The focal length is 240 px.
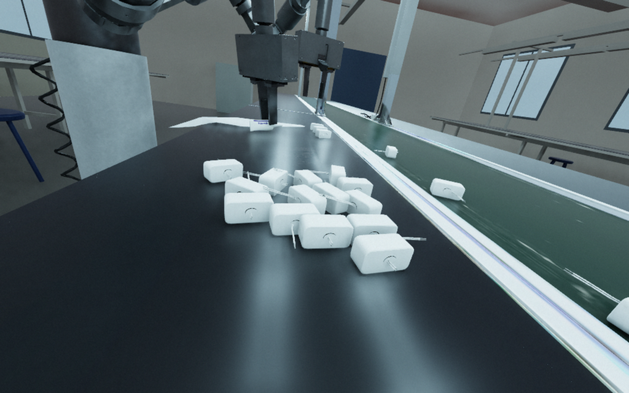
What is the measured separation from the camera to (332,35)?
1.121 metres

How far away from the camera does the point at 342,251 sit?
0.183m

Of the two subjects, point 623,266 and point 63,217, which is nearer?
point 63,217

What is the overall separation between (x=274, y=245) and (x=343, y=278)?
0.184 feet

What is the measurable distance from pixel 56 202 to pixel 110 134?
0.413 meters

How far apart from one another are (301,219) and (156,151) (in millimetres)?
274

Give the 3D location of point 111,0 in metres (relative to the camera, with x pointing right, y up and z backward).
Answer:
(-0.196, 0.189, -0.230)

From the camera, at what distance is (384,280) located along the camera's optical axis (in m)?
0.160

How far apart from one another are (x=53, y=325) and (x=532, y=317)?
25.3 centimetres

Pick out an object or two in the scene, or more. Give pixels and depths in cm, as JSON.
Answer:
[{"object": "white box", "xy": [338, 227], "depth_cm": 17.6}, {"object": "white belt rail", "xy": [534, 299], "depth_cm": 16.0}]

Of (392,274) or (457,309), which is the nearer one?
(457,309)

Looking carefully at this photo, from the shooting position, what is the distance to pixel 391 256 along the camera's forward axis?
161 mm

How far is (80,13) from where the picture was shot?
1.387 ft

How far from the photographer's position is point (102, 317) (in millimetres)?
109

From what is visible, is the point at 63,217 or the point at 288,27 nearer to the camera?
the point at 63,217

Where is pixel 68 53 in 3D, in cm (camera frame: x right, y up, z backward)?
(-44.8, 26.0, -43.5)

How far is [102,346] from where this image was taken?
98 millimetres

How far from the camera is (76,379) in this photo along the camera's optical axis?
8.7 centimetres
